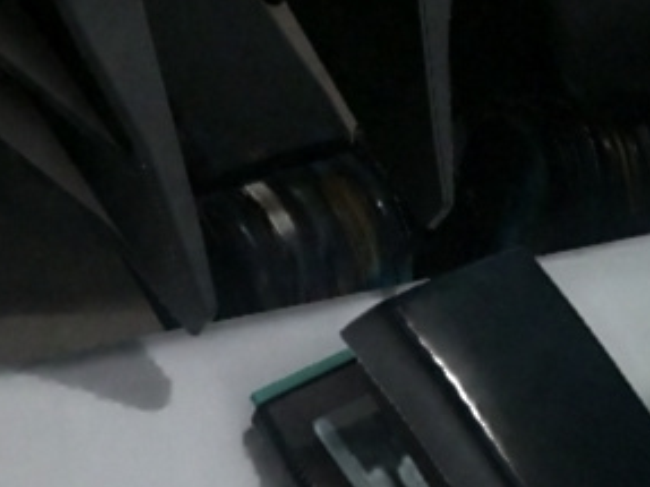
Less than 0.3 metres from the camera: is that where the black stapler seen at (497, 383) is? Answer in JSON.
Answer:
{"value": true}
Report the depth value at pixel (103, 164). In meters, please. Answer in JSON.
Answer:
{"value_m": 0.281}
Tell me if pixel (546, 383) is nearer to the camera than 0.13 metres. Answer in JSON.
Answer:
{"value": false}
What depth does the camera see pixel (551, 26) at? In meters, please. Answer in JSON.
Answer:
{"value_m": 0.695}
